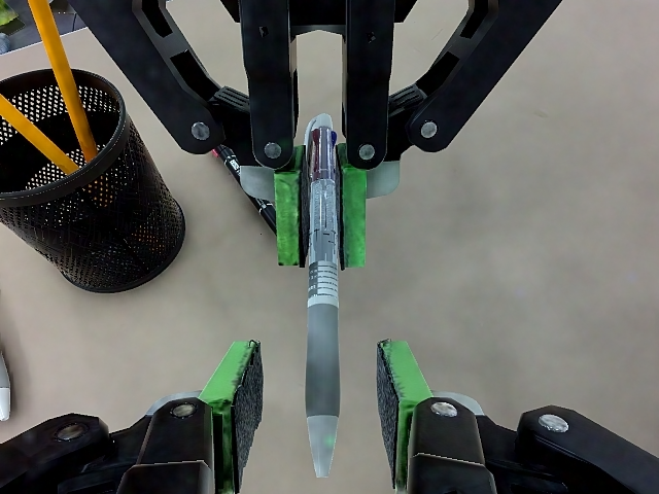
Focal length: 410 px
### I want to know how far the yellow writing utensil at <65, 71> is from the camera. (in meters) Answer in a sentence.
From the lens, the yellow writing utensil at <65, 71> is about 0.202 meters away.

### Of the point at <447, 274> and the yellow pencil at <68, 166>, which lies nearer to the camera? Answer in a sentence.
Depth-wise, of the point at <447, 274> and the yellow pencil at <68, 166>, the nearer is the yellow pencil at <68, 166>.

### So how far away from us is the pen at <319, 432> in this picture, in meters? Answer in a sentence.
Along the camera's viewing axis, the pen at <319, 432> is 0.119 meters out.

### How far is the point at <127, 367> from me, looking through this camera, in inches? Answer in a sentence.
The estimated depth of the point at <127, 367> from the camera is 9.1 inches.

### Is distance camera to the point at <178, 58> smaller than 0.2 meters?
Yes

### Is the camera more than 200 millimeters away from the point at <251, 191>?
No

